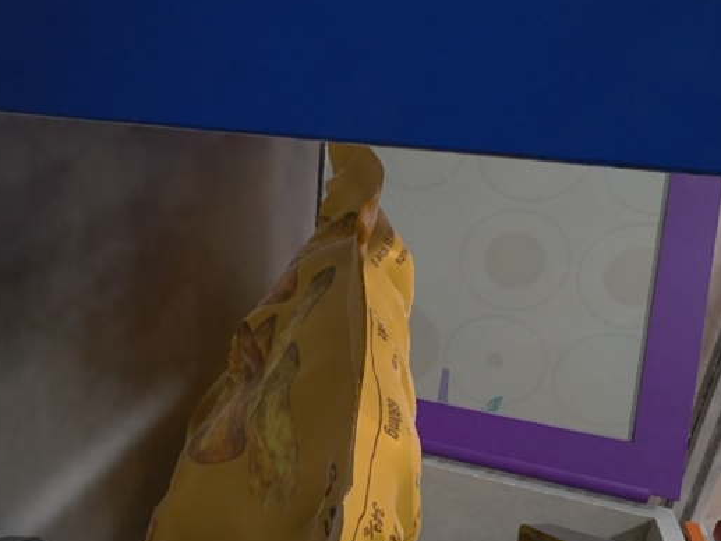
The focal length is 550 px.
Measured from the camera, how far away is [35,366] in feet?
0.233

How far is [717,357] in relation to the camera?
543mm

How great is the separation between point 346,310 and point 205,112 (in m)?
0.067

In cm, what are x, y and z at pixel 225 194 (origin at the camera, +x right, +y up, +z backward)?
(-3.1, 1.7, -12.2)

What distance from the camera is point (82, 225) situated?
0.077 m

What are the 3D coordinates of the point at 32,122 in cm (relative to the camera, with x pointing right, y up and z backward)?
(-4.1, 1.8, -6.6)

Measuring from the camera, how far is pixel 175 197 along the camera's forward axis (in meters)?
0.101

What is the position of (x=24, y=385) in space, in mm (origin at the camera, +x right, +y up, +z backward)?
(-46, -16, -70)

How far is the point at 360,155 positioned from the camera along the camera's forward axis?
0.451 feet

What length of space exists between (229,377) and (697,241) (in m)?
0.194

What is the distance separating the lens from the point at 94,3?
22mm

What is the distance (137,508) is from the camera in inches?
4.04

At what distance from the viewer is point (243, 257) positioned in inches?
5.42

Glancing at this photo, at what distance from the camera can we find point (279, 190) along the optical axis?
0.157 m

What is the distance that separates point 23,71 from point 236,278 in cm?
11.3
